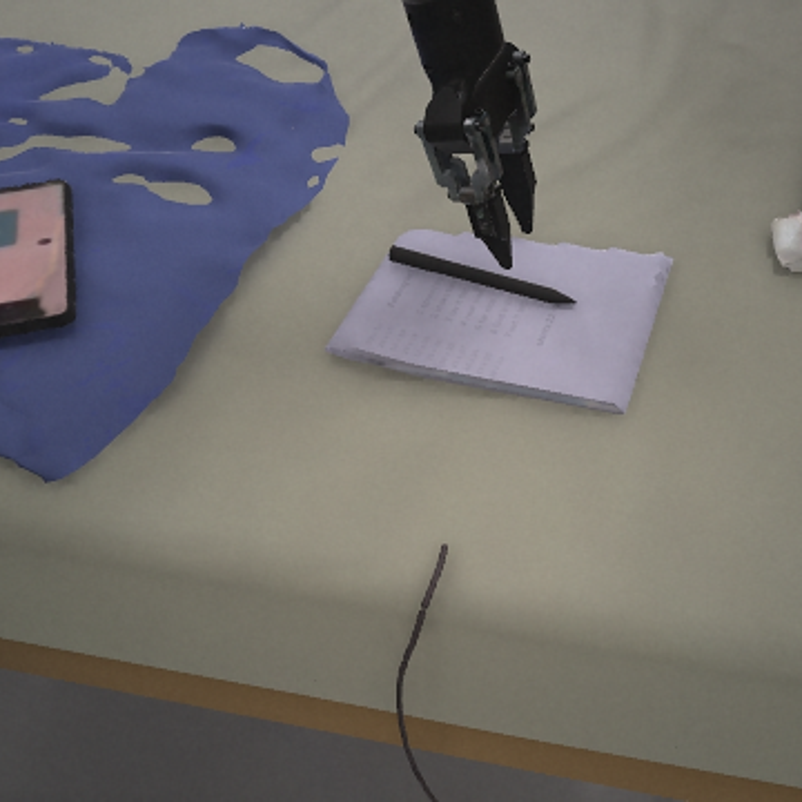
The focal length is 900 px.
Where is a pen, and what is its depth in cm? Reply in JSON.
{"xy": [486, 277], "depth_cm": 63.5}
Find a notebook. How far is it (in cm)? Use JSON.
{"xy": [462, 337], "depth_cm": 60.9}
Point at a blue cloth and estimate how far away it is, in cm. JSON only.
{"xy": [145, 275], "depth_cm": 65.7}
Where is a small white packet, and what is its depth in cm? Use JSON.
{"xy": [800, 255], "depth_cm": 65.3}
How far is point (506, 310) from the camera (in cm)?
62.5
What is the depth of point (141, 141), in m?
0.774
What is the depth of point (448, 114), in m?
0.499
